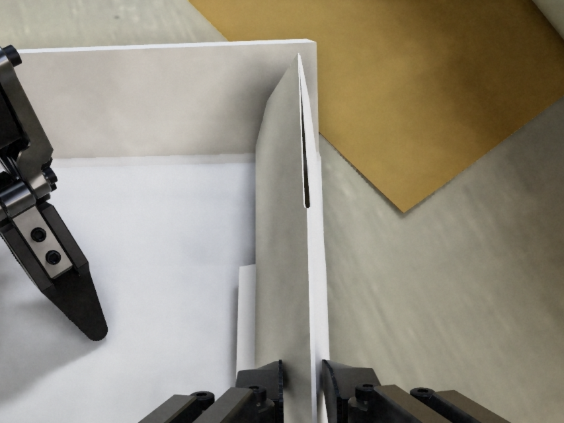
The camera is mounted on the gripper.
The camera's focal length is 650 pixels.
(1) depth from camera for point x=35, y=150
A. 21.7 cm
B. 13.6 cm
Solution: A
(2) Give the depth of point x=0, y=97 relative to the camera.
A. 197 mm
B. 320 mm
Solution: A
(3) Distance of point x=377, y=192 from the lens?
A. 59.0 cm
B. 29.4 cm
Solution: B
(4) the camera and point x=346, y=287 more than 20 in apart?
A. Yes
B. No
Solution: B
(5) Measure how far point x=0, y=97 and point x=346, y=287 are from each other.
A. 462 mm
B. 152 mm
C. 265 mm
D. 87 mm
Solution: B
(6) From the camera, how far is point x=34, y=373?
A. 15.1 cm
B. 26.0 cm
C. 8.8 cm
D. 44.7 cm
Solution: B
